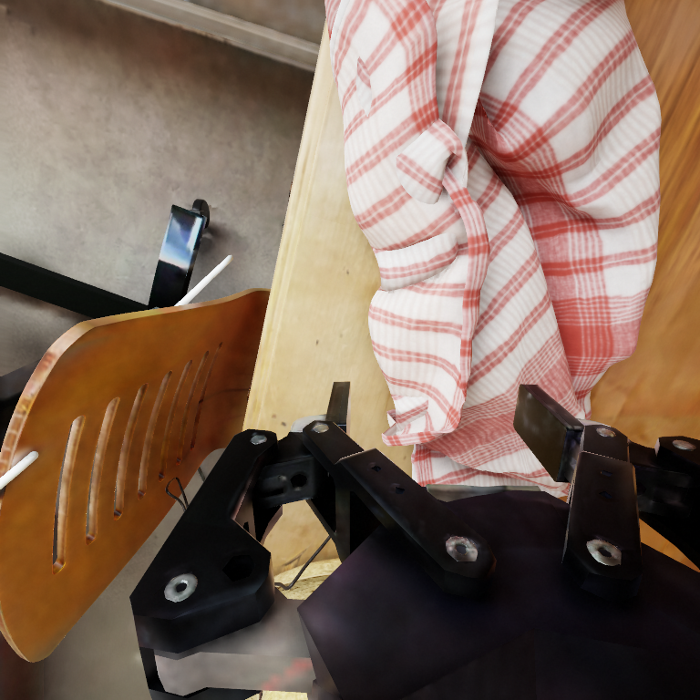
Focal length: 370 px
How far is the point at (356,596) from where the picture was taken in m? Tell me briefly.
About 0.066 m from the camera.

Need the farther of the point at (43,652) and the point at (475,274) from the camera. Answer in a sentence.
That's the point at (43,652).

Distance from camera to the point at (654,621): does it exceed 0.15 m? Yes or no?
No.

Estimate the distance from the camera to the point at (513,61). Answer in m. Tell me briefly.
About 0.204 m from the camera.

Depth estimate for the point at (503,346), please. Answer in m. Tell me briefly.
Depth: 0.253 m.

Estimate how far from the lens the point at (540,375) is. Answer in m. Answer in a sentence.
It's about 0.273 m away.

